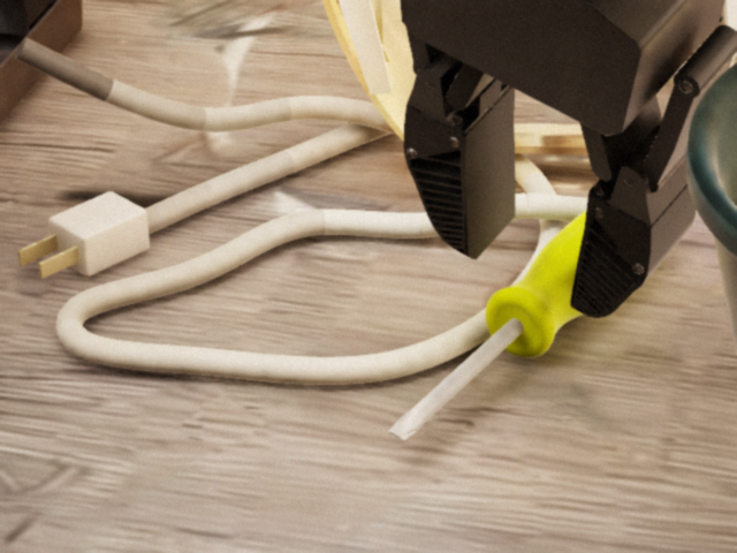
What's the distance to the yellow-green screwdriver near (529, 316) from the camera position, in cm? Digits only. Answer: 85.5
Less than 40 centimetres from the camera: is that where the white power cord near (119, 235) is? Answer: No.
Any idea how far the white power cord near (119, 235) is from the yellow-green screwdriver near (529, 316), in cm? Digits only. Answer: 15.5
